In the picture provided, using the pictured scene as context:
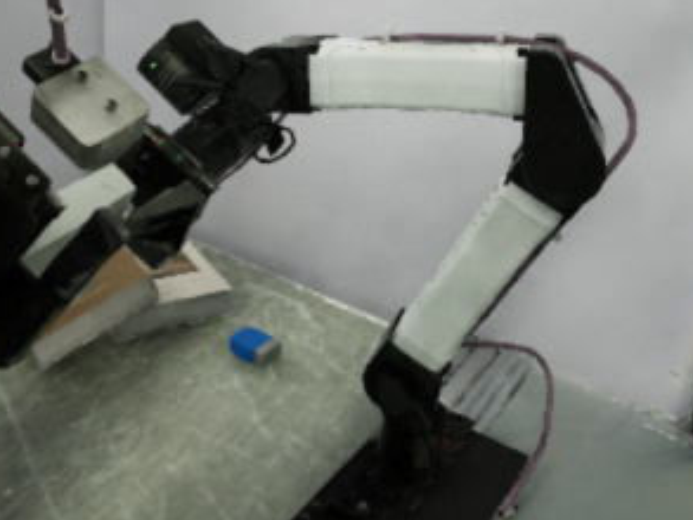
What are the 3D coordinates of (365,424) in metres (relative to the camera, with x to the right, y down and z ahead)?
(0.021, 0.178, 0.846)

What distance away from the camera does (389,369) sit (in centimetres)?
70.9

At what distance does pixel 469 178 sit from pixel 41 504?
1.964ft

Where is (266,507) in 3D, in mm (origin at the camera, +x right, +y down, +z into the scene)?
(-75, 228, 727)

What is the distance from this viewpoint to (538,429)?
2.856ft

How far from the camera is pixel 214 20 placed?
108.4 cm

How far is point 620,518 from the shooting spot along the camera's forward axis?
76.7cm

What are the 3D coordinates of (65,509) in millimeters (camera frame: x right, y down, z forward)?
(-252, 221, 698)

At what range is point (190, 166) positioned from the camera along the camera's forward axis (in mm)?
598

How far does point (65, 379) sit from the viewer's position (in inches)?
33.72

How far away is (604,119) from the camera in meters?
0.845

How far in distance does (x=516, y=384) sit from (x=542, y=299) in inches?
4.41

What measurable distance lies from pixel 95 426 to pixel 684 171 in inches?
27.18

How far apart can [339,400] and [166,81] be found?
0.417 m

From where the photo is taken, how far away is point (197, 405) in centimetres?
84.3

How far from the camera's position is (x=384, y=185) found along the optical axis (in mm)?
1028
